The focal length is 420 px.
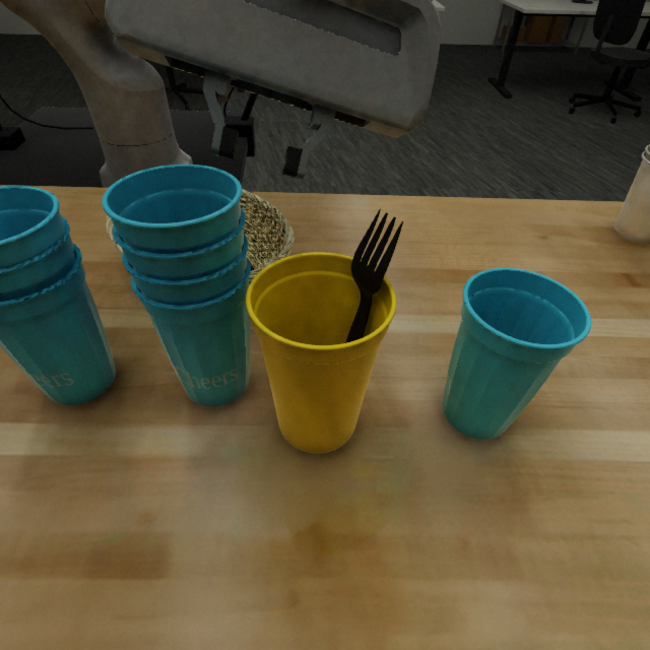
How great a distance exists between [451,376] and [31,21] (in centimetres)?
65.4

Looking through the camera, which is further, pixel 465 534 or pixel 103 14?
pixel 103 14

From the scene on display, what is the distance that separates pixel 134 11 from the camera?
0.238 metres

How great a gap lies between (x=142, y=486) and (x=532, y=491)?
10.65 inches

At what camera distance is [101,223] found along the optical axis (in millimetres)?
530

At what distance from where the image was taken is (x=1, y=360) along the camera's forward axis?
36.5cm

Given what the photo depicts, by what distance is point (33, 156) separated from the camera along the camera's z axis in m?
0.900

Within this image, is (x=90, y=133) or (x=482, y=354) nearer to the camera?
(x=482, y=354)

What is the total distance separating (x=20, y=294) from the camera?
0.823ft

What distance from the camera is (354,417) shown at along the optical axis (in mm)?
296

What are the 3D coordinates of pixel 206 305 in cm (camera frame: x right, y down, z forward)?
(-7.1, -1.2, 25.1)

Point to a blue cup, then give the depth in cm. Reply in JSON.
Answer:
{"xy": [485, 372], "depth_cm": 26.8}

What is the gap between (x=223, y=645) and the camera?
0.744ft

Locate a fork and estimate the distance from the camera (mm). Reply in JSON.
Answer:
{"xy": [365, 273], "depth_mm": 252}

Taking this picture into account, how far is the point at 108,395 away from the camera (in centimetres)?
34.2

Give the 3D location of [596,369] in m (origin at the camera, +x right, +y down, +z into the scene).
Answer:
(0.245, 0.040, 0.379)

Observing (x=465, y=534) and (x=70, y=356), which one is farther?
(x=70, y=356)

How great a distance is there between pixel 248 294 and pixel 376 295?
0.080 m

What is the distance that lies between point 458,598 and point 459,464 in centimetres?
8.7

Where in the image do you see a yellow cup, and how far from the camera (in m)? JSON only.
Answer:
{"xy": [302, 350], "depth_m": 0.217}
